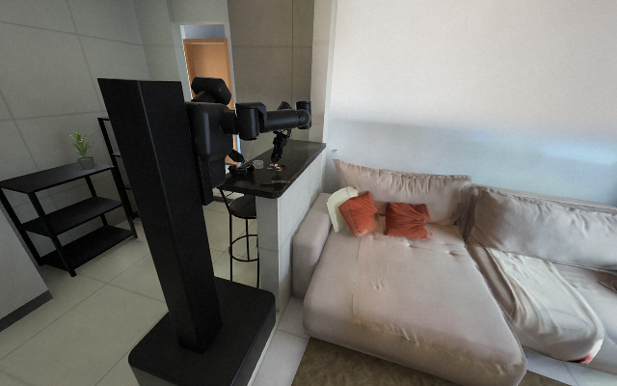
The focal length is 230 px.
[request] Depth to the black bar stool at pixel (244, 206), please.
[reply] 1.73 meters
[request] Is the separation between the point at (189, 115) and the camera under 0.5 meters?
[reply] no
[request] What is the direct line distance between the orange cushion at pixel (410, 226) and the cream cushion at pixel (332, 208)?
[reply] 0.74 meters
[request] Distance, the black bar stool at pixel (244, 206) to the point at (317, 209)?
[reply] 0.69 meters
[request] is the cream cushion at pixel (332, 208) closer than 4 meters to the camera
[reply] yes
[request] Could you work out the distance between the point at (4, 227) and the point at (189, 115)?
[reply] 1.71 meters
[request] how far is it the point at (277, 263) to the point at (285, 200)
[reply] 0.44 meters
[request] Tell me the distance from the viewpoint to the point at (4, 227).
[reply] 1.49 meters
